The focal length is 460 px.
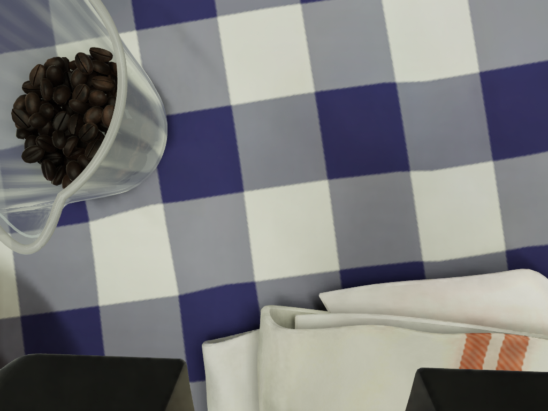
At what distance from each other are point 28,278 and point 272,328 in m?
0.128

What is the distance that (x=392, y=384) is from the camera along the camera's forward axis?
7.61 inches

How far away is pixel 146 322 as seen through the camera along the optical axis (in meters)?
0.223

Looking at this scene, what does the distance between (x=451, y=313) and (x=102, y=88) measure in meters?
0.184

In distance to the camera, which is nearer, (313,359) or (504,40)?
(313,359)

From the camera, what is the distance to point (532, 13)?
0.217m

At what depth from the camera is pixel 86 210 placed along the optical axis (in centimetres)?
22.4

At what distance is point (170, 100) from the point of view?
0.730 ft

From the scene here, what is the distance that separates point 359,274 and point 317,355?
0.171ft

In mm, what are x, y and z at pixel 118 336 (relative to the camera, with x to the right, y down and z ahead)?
(-76, 64, 224)

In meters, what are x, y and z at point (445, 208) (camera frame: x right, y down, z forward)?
(0.082, 0.001, 0.219)

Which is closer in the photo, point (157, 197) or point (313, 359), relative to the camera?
point (313, 359)

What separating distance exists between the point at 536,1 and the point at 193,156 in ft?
0.590

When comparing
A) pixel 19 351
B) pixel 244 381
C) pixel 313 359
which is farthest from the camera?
pixel 19 351

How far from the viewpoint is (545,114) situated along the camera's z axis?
217mm

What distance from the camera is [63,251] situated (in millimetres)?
224

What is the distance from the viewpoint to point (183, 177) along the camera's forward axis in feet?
0.730

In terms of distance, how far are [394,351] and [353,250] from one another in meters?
0.050

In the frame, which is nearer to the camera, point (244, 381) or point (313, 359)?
point (313, 359)

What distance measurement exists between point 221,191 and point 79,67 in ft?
0.272

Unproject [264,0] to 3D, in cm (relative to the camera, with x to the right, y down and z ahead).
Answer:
(-0.5, -9.9, 22.1)

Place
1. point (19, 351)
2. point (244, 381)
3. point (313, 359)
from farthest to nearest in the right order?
point (19, 351)
point (244, 381)
point (313, 359)

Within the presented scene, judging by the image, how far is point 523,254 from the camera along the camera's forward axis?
0.715 feet
